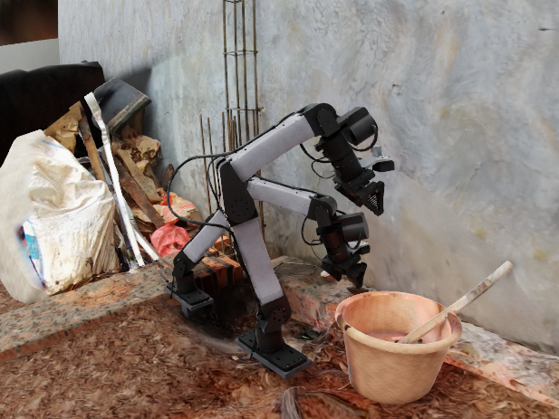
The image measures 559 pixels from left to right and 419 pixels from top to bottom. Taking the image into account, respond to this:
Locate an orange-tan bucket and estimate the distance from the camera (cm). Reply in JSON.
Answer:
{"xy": [366, 313], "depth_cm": 99.1}

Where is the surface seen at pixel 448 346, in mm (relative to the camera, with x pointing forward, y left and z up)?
(760, -322, -263)

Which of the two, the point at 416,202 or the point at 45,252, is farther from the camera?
the point at 45,252

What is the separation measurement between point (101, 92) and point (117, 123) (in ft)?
0.987

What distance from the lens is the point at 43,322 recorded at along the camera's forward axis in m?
1.247

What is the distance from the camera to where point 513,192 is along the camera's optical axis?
2.885 feet

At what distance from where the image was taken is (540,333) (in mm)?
871

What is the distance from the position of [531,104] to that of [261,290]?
2.349ft

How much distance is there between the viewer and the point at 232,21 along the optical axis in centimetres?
161.9

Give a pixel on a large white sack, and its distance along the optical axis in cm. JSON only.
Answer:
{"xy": [64, 221], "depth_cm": 165.0}

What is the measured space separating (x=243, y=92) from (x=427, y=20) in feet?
2.812

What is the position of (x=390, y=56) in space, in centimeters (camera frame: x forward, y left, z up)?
(107.6, -28.0, 41.0)

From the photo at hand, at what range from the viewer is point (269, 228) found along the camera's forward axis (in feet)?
5.615

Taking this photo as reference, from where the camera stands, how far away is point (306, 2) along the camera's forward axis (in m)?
1.274

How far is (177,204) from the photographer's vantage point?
2.168m

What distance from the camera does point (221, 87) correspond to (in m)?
1.781

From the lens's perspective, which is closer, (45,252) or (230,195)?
(230,195)

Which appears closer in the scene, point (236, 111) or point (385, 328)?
point (385, 328)

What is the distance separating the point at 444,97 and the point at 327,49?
433 mm

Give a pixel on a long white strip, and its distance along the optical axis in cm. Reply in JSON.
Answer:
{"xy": [91, 102], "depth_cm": 227.5}

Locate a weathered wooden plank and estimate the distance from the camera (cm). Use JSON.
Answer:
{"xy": [139, 176], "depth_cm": 223.1}
